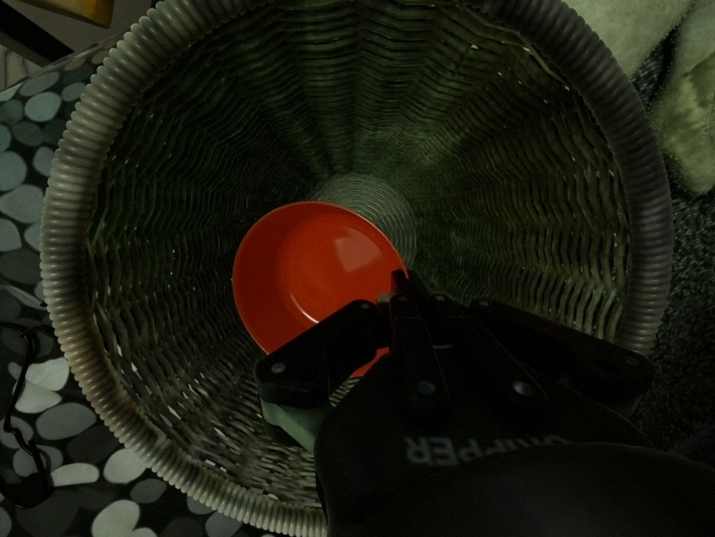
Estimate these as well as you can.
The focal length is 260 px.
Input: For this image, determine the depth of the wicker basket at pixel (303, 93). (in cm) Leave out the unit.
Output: 15.6
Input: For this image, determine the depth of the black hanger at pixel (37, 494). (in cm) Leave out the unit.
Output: 36.4
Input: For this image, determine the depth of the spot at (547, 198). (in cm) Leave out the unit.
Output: 15.3
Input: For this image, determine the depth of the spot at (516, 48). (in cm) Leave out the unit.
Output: 10.6
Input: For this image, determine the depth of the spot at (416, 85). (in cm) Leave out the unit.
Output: 14.9
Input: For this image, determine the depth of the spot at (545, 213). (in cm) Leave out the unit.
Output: 16.1
